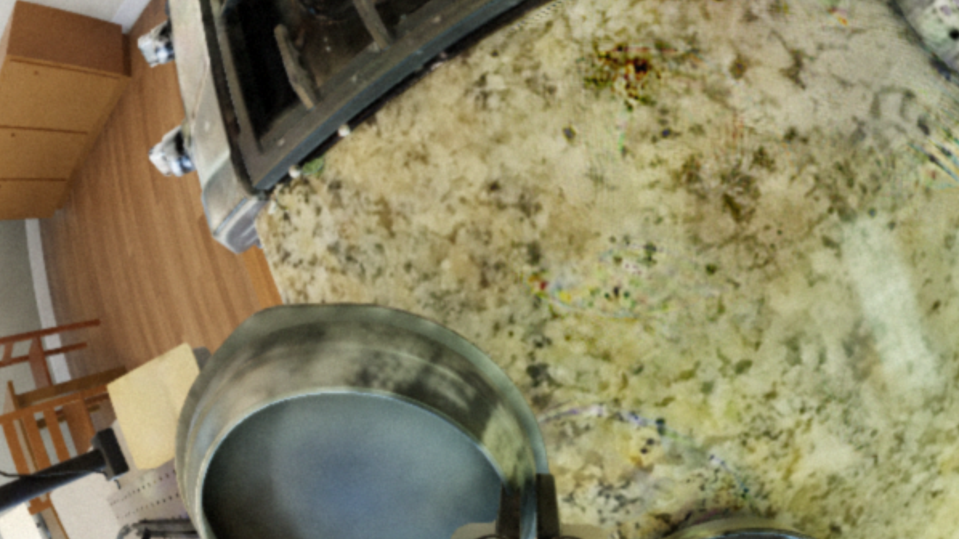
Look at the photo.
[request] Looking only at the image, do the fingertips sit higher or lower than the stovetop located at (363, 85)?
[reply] The fingertips are lower in the image.
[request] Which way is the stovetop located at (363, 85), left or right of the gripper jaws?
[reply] Left, as far as I can tell.
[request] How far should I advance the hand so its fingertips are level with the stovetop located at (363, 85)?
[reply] Still 10.7 centimeters.
